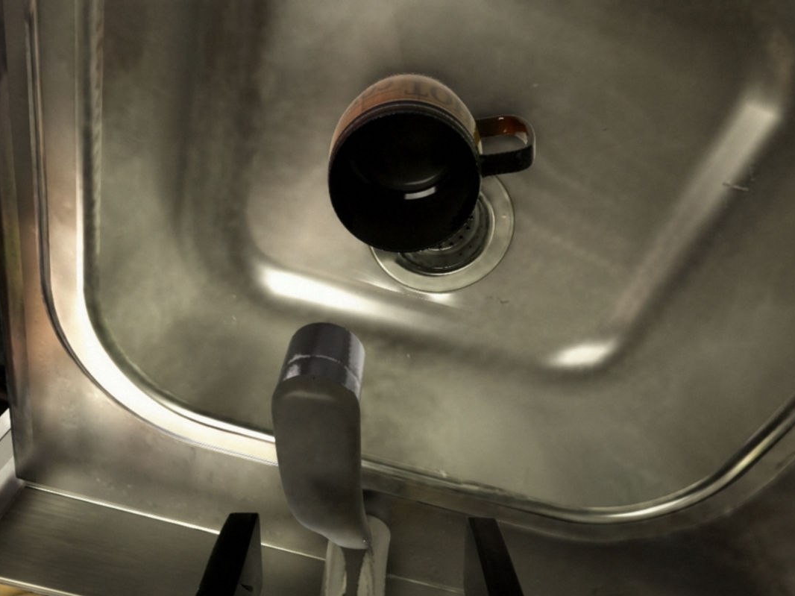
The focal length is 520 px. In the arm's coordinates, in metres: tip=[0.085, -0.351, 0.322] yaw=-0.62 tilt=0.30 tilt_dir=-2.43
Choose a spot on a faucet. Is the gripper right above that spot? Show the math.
Faucet: at (333, 478)
Going straight down, the gripper lands at: (396, 171)
Offset right in the picture ~ -0.009 m
Offset up in the picture ~ -0.004 m
Picture right, in the arm's axes = (cos(yaw), sin(yaw)) = (cos(-0.62), sin(-0.62)) = (0.814, -0.581)
Picture up, in the arm's axes = (-sin(yaw), cos(yaw)) = (0.581, 0.814)
Move = offset right * picture right + offset up * picture up = -0.009 * (0.814, -0.581) + (-0.004) * (0.581, 0.814) = (-0.010, 0.002) m
Target = tip + move = (0.085, -0.351) + (-0.010, 0.002) = (0.075, -0.349) m
Length of the move = sqrt((-0.010)**2 + 0.002**2) = 0.010 m
Lined up (within 0.02 m)? 0.010 < 0.02, so yes
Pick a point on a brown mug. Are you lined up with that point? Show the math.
Brown mug: at (377, 186)
Going straight down, the gripper lands at: (396, 171)
Offset right in the picture ~ -0.013 m
Offset up in the picture ~ -0.009 m
Picture right, in the arm's axes = (cos(yaw), sin(yaw)) = (cos(-0.62), sin(-0.62)) = (0.814, -0.581)
Picture up, in the arm's axes = (-sin(yaw), cos(yaw)) = (0.581, 0.814)
Move = offset right * picture right + offset up * picture up = -0.013 * (0.814, -0.581) + (-0.009) * (0.581, 0.814) = (-0.016, 0.000) m
Target = tip + move = (0.085, -0.351) + (-0.016, 0.000) = (0.069, -0.351) m
Length of the move = sqrt((-0.016)**2 + 0.000**2) = 0.016 m
Lined up (within 0.02 m)? 0.016 < 0.02, so yes
